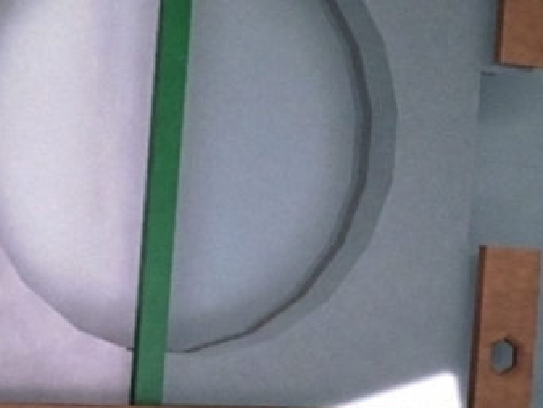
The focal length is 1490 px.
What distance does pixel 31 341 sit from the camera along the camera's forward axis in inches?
11.29

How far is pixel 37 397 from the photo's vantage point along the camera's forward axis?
0.943ft

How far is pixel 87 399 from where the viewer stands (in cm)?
29.2

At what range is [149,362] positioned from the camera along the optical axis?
0.29 m

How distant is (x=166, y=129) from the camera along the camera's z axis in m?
0.30
